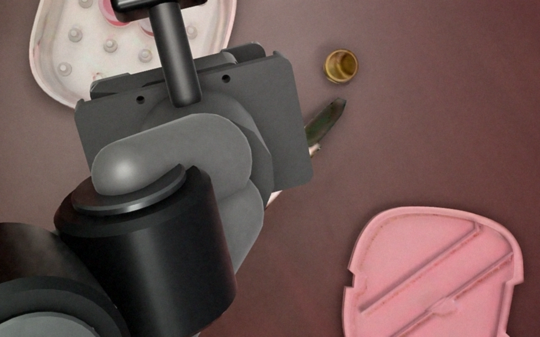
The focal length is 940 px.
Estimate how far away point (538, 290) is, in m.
0.626
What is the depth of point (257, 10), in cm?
61.1
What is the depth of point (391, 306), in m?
0.614
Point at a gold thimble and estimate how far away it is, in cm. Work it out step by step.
Pixel: (344, 66)
Edges: (328, 78), (353, 53)
Size in the image = sqrt((353 - 328)^2 + (78 - 53)^2) = 35 px
True size ≈ 2.3 cm
Depth = focal length * true size / size in the image = 940 * 2.3 / 35 = 61.8 cm
